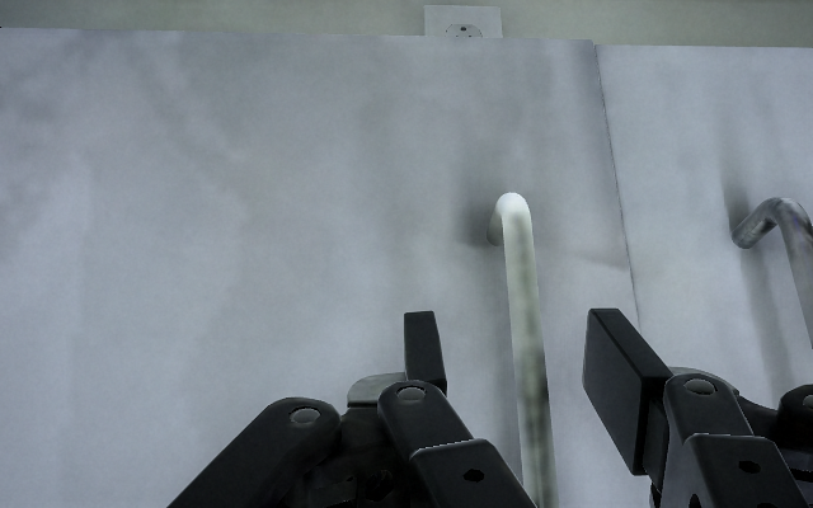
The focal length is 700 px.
For the fingers to line up with pixel (343, 363), the hand should shift 4.1 cm to the left.
In the wrist view, the vertical jog that puts the tool tip in line with pixel (107, 172) is 3.1 cm up.
Relative to where the jaws point in the wrist view, pixel (343, 363) is 1.5 cm down.
The fingertips would draw level with pixel (343, 363) after a forward move of 2.0 cm.
In the pointing direction, the distance still to close between the jaws and pixel (107, 172) is 6.1 cm.
The distance from the camera to pixel (802, 339) is 20.3 cm.
